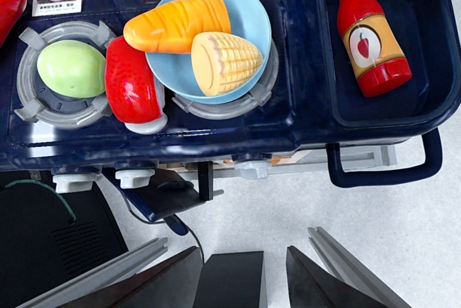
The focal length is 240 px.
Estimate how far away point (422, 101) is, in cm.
18.5
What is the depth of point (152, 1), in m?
0.180
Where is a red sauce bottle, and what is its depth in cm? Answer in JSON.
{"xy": [369, 51], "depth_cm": 16.1}
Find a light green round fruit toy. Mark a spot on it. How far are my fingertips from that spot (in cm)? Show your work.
Where the fingertips would meet: pixel (243, 253), depth ≈ 9.8 cm
Light green round fruit toy: pixel (71, 72), depth ≈ 13.1 cm
Forward = object depth - fingertip depth = 13.1 - 9.8 = 3.3 cm
Right of the fingertips ≈ -9.7 cm
Down from the fingertips ≈ -8.4 cm
Distance = √(forward² + right² + down²) = √(3.3² + (-9.7)² + (-8.4)²) = 13.2 cm
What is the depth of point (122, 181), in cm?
16.6
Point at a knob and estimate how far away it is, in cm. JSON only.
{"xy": [254, 173], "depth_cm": 16.8}
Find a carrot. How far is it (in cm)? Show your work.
Position in the image: (181, 17)
Opposite edges: (124, 38), (228, 17)
Size in the image = √((228 - 124)² + (38 - 17)²) = 106 px
Actual size ≈ 5.6 cm
Distance = focal length × actual size / size in the image = 240 × 5.6 / 106 = 12.7 cm
